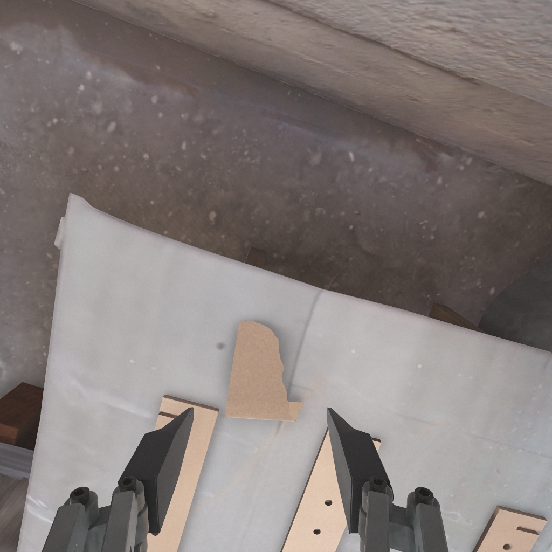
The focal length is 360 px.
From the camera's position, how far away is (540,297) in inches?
29.90

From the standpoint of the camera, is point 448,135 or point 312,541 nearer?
point 312,541

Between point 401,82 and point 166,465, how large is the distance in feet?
2.154

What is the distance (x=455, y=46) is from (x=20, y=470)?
1141mm

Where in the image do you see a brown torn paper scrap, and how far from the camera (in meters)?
(256,343), 0.199 meters

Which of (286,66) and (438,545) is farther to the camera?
(286,66)

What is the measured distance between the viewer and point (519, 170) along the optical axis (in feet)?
2.831

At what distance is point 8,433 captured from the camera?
855 mm

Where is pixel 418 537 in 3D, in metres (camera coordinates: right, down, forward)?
(0.037, 0.069, 0.094)

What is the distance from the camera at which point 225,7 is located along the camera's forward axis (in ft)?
1.795

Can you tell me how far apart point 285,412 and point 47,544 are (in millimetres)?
120

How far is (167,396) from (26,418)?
92.1cm

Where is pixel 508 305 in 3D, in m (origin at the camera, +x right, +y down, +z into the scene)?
(0.537, 0.068, 0.823)

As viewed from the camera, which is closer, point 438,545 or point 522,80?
point 438,545

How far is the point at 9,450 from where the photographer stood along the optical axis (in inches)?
32.73

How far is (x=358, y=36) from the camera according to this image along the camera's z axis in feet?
1.623

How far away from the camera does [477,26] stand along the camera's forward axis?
38.5 centimetres

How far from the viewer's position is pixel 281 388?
0.625 feet
